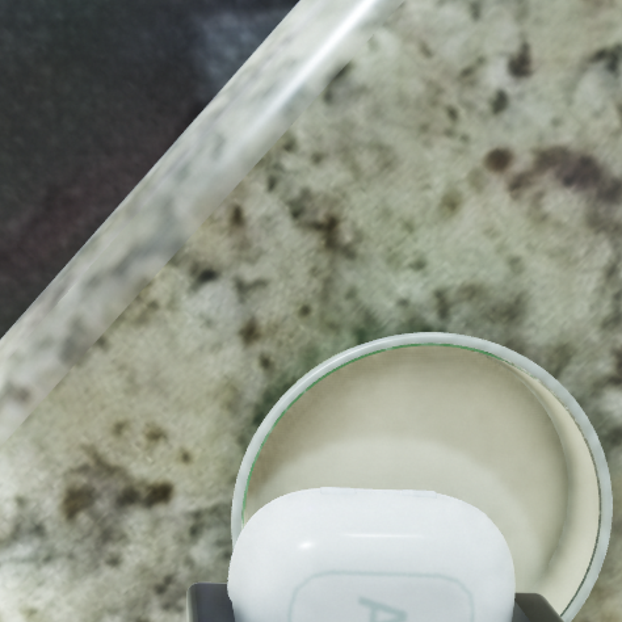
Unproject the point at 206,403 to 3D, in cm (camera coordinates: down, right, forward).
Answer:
(1.9, -2.2, 20.7)

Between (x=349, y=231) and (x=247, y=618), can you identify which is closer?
(x=247, y=618)

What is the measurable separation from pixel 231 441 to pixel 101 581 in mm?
42

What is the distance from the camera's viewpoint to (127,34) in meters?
1.135

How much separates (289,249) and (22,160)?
39.22 inches

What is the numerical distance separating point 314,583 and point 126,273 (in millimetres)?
85

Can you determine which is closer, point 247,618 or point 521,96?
point 247,618

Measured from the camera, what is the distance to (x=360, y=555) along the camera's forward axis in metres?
0.145

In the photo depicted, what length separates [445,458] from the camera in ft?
0.693

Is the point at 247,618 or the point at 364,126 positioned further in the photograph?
the point at 364,126

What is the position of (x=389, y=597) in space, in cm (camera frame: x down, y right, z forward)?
(4.2, 1.2, 14.6)

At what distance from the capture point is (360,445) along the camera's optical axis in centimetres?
20.9

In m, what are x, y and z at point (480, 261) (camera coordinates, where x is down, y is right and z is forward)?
(-0.009, 0.034, 0.210)

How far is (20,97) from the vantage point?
1.130 meters

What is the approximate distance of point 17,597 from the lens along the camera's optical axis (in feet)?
0.680

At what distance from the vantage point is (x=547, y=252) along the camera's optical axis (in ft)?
0.691

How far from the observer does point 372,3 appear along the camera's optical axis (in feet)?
0.667

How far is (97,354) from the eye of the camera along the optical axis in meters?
0.204

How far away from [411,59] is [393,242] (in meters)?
0.034

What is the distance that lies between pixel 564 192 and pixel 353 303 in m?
0.047
